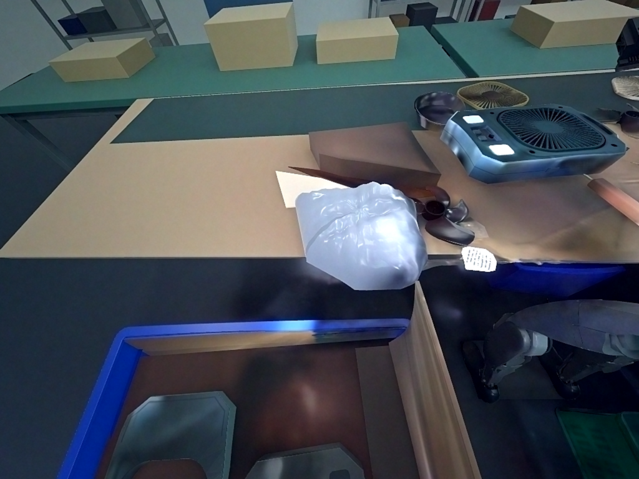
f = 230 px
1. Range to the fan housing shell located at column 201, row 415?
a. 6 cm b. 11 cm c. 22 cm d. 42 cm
d
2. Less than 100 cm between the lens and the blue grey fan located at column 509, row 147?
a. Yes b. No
a
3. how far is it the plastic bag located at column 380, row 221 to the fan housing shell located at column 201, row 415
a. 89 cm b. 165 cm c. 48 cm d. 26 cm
c
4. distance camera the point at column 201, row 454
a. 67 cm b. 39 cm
b
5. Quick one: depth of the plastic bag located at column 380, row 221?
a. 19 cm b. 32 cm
b
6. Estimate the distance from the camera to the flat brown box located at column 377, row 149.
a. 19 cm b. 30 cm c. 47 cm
c
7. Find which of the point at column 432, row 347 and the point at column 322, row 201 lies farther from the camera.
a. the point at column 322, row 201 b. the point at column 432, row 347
a
